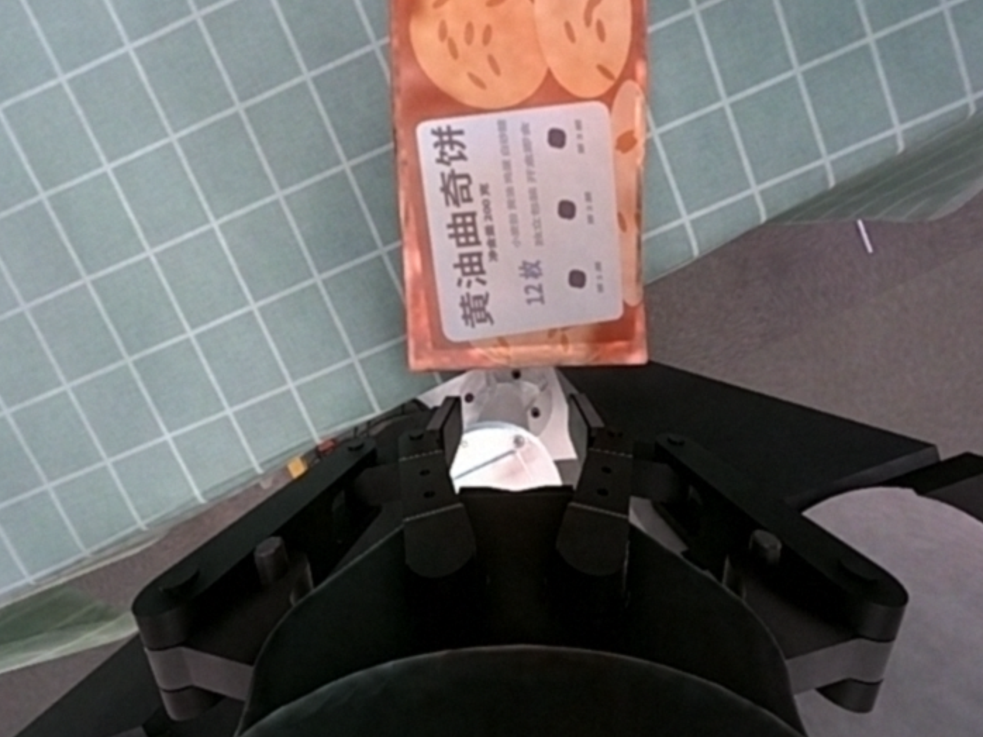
Relative to my fingers, pixel (147, 11) is on my left.
Along the gripper's pointing direction, pixel (147, 11) lies ahead of the fingertips by 0.049 metres.
The horizontal offset in the image from the tool tip to pixel (231, 407) is 0.157 metres to the left.
To center on pixel (968, 140), the arm must translate right.
In the wrist camera frame, the gripper points at pixel (968, 140) by going up.
Ignoring sideways offset, pixel (968, 140) is ahead of the fingertips along the gripper's axis by 0.118 metres.
